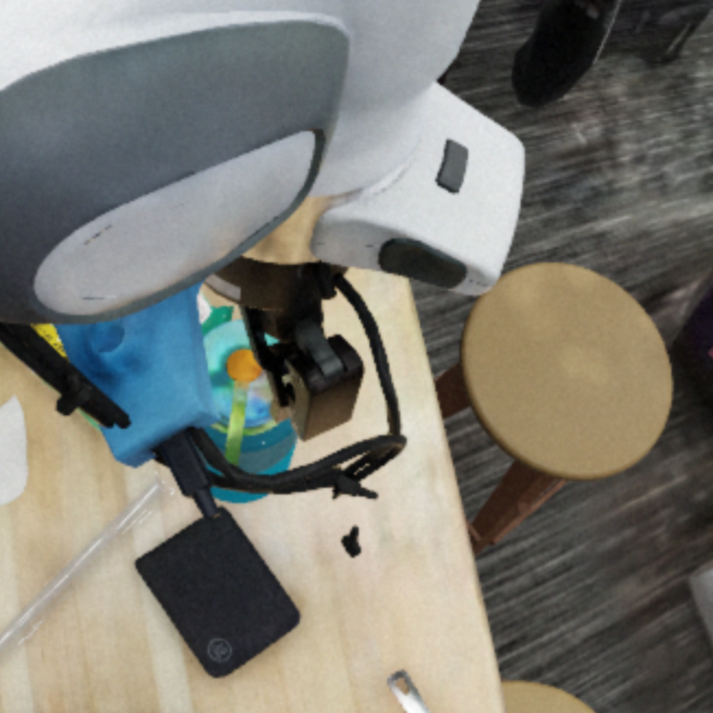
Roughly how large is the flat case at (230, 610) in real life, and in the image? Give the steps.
True size ≈ 12.0 cm
Opposite edges: (177, 533), (260, 652)
Size in the image = sqrt((260 - 177)^2 + (652 - 533)^2) = 145 px
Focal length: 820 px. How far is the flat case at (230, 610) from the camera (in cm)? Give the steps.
Distance = focal length * true size / size in the image = 820 * 12.0 / 145 = 67.9 cm
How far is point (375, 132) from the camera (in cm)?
22.7
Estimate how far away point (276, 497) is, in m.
0.700
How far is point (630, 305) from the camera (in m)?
1.205
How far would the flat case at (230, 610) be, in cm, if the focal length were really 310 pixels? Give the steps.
Distance = focal length * true size / size in the image = 310 * 12.0 / 145 = 25.7 cm
